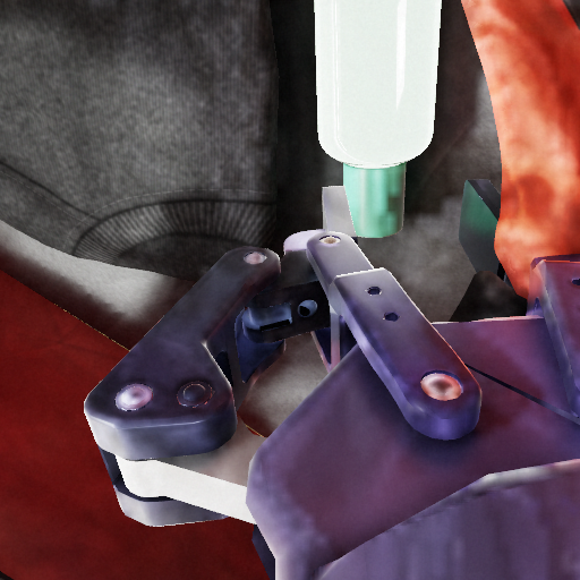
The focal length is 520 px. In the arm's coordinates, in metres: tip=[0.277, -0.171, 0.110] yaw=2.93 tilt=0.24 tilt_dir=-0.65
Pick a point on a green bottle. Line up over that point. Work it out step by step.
Green bottle: at (366, 65)
Where the gripper would land: (402, 194)
Offset right in the picture ≈ -0.013 m
Offset up in the picture ≈ 0.043 m
Picture right, in the arm's axes = (cos(yaw), sin(yaw)) = (cos(2.93), sin(2.93)) = (-0.978, 0.210)
Picture up, in the arm's axes = (-sin(yaw), cos(yaw)) = (-0.210, -0.978)
Move = offset right × picture right + offset up × picture up = -0.013 × (-0.978, 0.210) + 0.043 × (-0.210, -0.978) = (0.004, -0.045) m
Target = tip + move = (0.277, -0.171) + (0.004, -0.045) = (0.281, -0.216) m
Length of the move = √(0.004² + (-0.045)²) = 0.045 m
Lined up already (within 0.02 m)? 0.045 ≥ 0.02, so no
